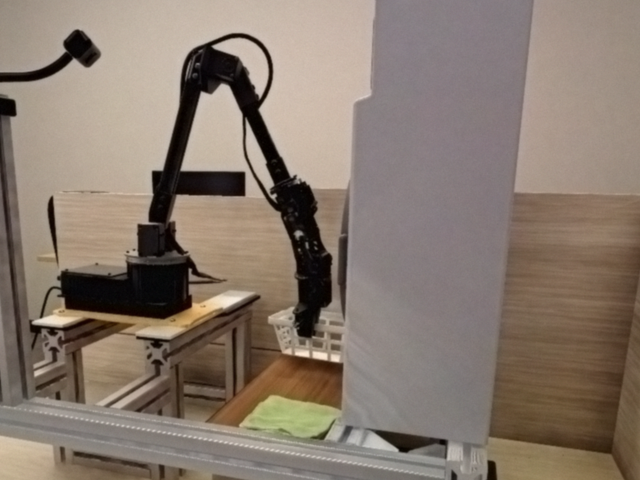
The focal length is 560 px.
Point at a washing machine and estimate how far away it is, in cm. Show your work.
Location: (465, 84)
Edge pixels: (349, 191), (511, 209)
Size in the image = √((511 − 349)² + (209 − 191)²) = 163 px
Actual size ≈ 15.6 cm
Depth = focal length × actual size ÷ size in the image = 560 × 15.6 ÷ 163 = 53.6 cm
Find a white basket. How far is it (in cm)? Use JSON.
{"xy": [281, 315], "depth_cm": 97.6}
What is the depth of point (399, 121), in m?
0.543
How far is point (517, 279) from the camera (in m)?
0.927
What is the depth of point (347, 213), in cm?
66.5
